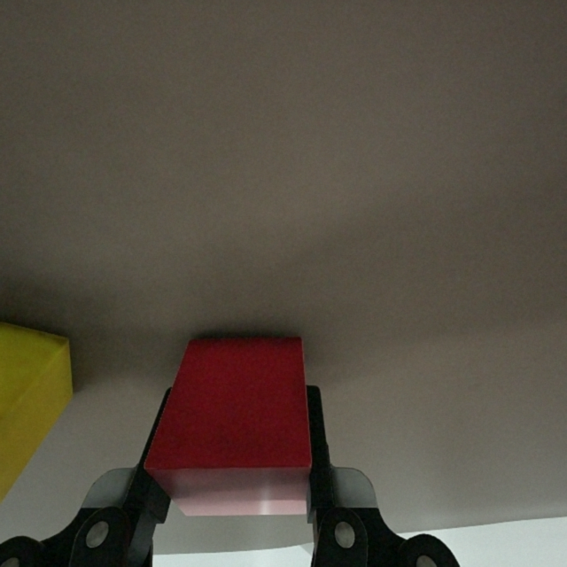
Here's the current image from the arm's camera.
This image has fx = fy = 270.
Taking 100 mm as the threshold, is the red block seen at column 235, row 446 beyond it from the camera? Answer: No
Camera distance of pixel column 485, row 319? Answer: 108 mm
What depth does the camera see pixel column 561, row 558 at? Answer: 480 mm
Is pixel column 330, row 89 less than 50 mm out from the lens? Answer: No
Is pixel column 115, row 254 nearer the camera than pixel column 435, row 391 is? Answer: Yes
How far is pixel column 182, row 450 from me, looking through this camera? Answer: 79 mm
